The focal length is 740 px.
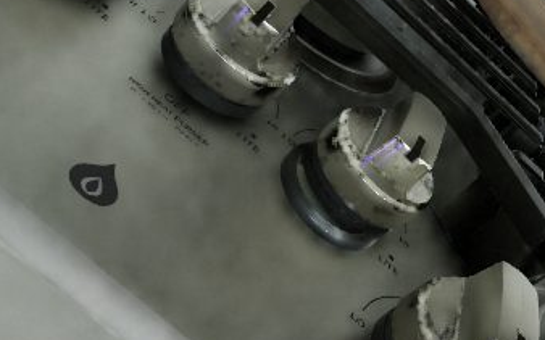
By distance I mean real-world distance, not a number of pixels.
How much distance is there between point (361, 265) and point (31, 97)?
112 millimetres

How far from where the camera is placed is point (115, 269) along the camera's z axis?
0.582 feet

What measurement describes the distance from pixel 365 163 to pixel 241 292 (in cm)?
6.0

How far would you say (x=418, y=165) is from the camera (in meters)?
0.224

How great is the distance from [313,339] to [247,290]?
2.3cm

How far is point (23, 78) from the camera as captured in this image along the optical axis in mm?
198

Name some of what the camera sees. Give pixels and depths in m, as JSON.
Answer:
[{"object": "black stove grate", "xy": [499, 179], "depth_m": 0.286}]

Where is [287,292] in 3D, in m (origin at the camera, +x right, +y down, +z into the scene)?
(0.004, 0.035, 0.209)

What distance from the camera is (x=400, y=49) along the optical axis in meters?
0.296

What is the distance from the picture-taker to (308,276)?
0.219 metres

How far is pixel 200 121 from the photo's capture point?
9.15 inches

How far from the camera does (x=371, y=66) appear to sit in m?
0.435

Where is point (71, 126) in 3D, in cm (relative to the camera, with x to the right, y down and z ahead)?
(-5.2, -1.1, 19.8)

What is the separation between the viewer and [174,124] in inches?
8.81
